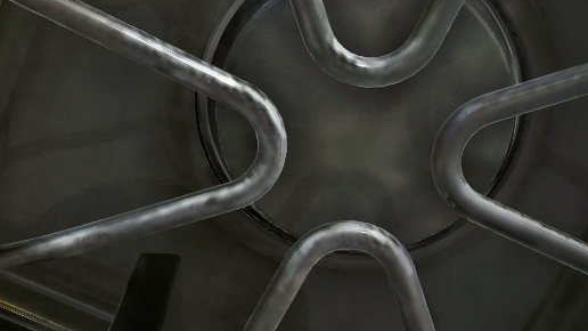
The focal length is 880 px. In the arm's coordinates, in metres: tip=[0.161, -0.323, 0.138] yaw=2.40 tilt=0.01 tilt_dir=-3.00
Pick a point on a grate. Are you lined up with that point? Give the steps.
Grate: at (107, 30)
Where the gripper would land: (373, 155)
Gap right in the picture ≈ -0.069 m
Gap up in the picture ≈ 0.035 m
Picture right, in the arm's axes = (cos(yaw), sin(yaw)) = (cos(2.40), sin(2.40)) = (-0.737, 0.675)
Picture up, in the arm's axes = (-sin(yaw), cos(yaw)) = (-0.675, -0.737)
Move = gap right × picture right + gap up × picture up = -0.069 × (-0.737, 0.675) + 0.035 × (-0.675, -0.737) = (0.027, -0.072) m
New position = tip + move = (0.161, -0.323) + (0.027, -0.072) = (0.188, -0.395) m
Length of the move = √(0.027² + (-0.072)²) = 0.077 m
Lined up (within 0.02 m)? 0.077 ≥ 0.02, so no
